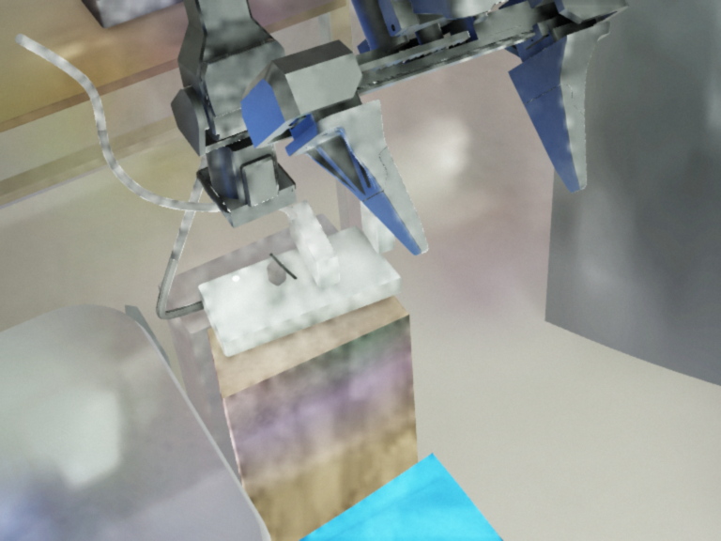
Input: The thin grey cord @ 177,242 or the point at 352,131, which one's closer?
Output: the point at 352,131
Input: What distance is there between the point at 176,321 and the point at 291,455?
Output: roughly 0.20 m
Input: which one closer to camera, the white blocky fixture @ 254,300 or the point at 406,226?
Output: the point at 406,226
